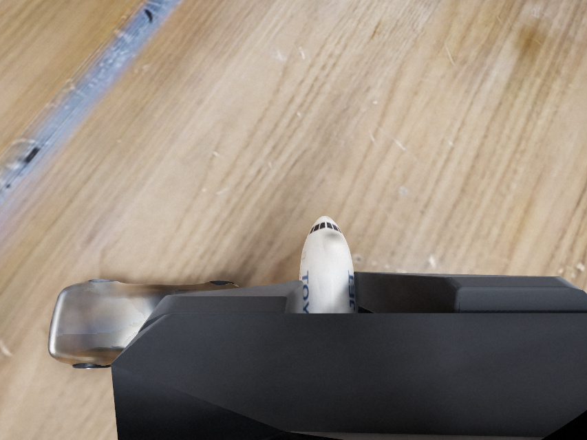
Measure the straight-line distance from the surface at (477, 90) to the surface at (371, 194). Use a full sentence.

The surface at (477, 90) and the surface at (371, 194) are 91 mm apart.

Order the surface at (393, 342) and the surface at (379, 222) by distance to the camera: which is closest? Use a full sentence.

Of the surface at (393, 342) and the surface at (379, 222), the shallower in depth is the surface at (393, 342).

How far would I have to move to get from the surface at (296, 192) to the surface at (393, 342) in a straight line? Use a full sentence.

The vector from the surface at (296, 192) to the surface at (393, 342) has a length of 170 mm.

Estimate how far the surface at (379, 222) lies from the surface at (453, 291) in the physical scene. Use a full sentence.

As the crow flies, the surface at (453, 291) to the surface at (379, 222) is 157 mm.

What's the range from the camera to the surface at (477, 90)? Use a full sentence.

The surface at (477, 90) sits 230 mm from the camera.

